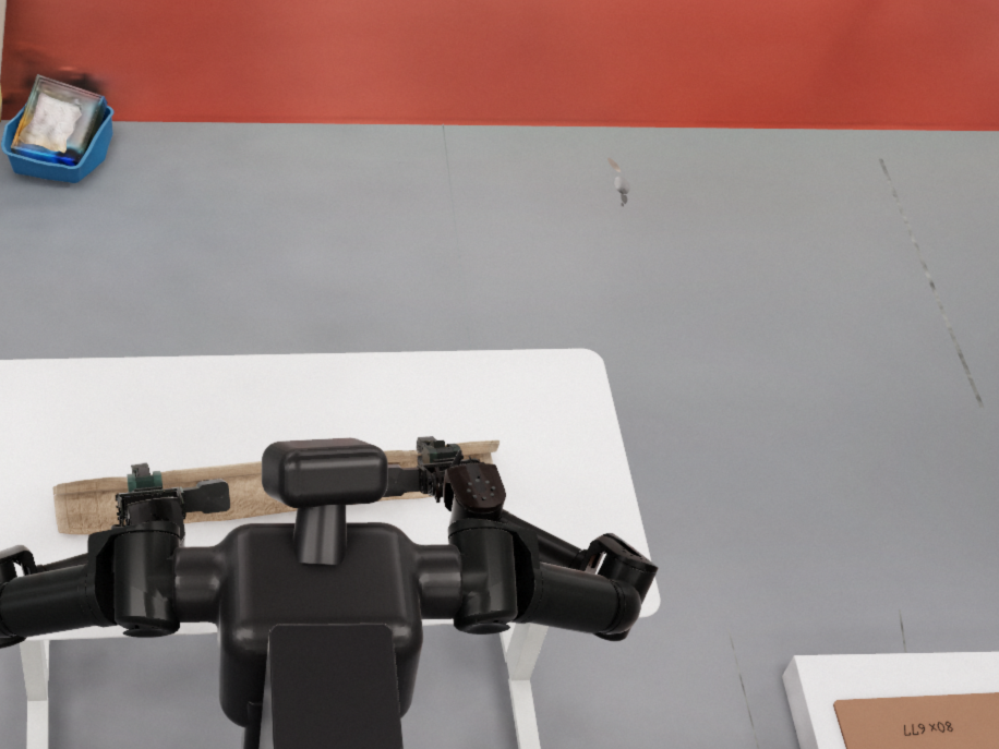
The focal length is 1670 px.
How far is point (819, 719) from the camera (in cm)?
354.0
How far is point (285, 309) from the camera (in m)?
4.259
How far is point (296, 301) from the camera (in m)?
4.277
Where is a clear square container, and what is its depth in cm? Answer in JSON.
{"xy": [64, 94], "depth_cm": 446.2}
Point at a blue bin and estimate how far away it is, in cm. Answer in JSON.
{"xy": [75, 171], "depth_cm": 442.2}
